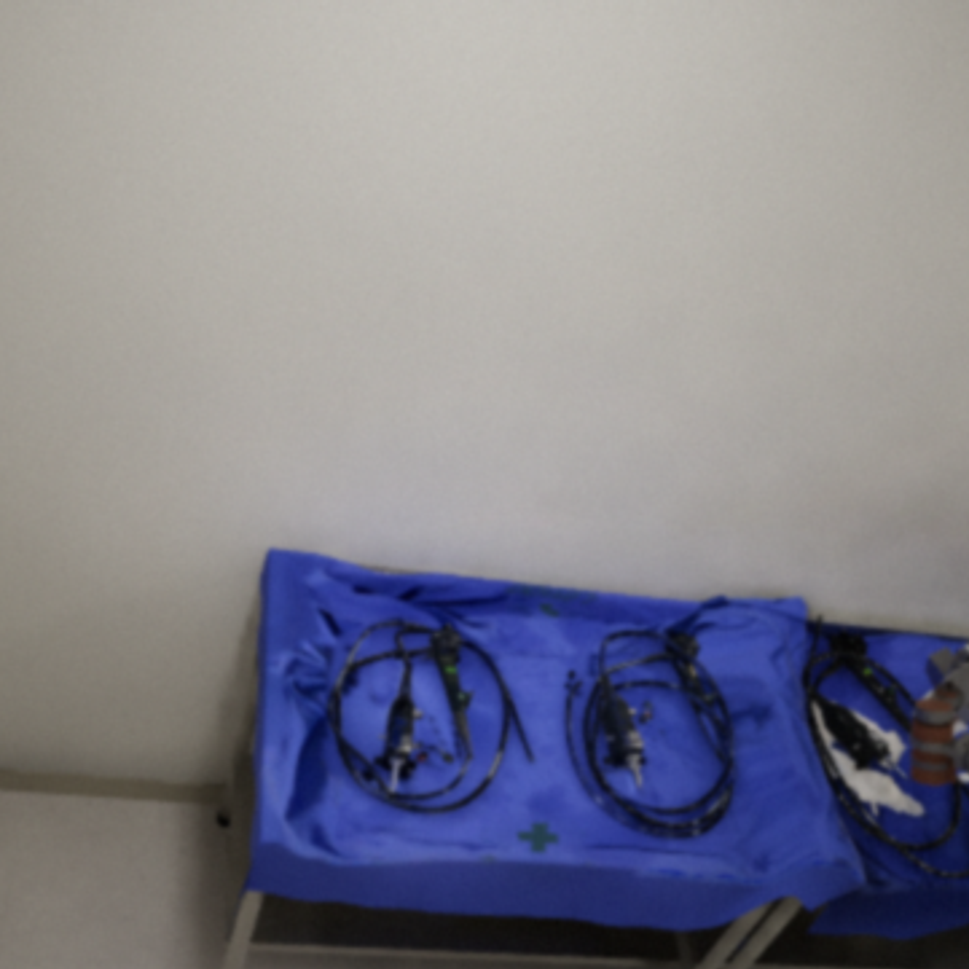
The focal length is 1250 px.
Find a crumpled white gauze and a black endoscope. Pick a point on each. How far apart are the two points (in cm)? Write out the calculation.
Crumpled white gauze: at (881, 790), depth: about 250.2 cm
Black endoscope: at (446, 658), depth: about 242.9 cm
Difference across the image: about 91.3 cm
Depth difference = 250.2 - 242.9 = 7.3 cm
Distance = sqrt(difference across the image^2 + depth difference^2) = sqrt(91.3^2 + 7.3^2) = 91.6 cm
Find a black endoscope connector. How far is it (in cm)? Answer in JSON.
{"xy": [621, 750], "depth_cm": 234.9}
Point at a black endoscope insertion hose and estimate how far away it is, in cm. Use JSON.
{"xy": [726, 798], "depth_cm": 239.2}
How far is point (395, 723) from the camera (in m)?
2.248
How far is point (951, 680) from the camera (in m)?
2.274
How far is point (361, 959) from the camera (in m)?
2.862
